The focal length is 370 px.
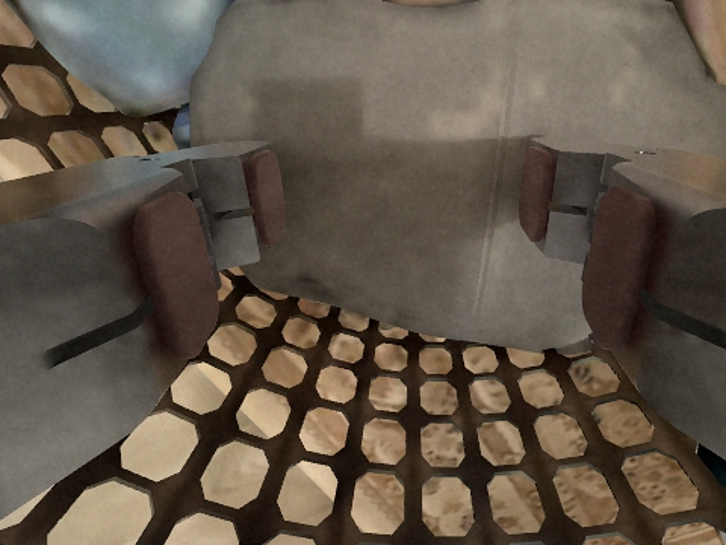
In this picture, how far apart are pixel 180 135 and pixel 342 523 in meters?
0.22

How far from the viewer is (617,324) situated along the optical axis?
0.201ft

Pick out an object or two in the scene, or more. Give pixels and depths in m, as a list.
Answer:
- black laundry basket [253,524]: 0.137 m

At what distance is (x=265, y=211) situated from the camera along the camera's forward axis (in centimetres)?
12.5

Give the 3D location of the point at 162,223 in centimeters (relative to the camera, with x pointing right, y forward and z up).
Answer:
(-3.3, 6.8, 0.8)

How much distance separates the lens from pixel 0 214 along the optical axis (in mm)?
54

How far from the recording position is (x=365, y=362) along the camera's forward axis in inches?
8.27

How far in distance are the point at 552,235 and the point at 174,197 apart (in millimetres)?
101

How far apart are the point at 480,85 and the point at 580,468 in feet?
1.71

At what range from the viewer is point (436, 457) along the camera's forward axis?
475 millimetres

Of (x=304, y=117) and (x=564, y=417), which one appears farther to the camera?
(x=564, y=417)

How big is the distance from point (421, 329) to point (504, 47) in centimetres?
14.0

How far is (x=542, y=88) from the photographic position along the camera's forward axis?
148 millimetres

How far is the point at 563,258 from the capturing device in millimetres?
111

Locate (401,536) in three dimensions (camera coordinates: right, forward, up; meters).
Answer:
(0.015, 0.140, -0.099)

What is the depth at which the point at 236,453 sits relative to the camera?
510mm

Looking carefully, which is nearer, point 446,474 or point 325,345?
point 446,474

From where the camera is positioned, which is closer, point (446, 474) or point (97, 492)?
point (446, 474)
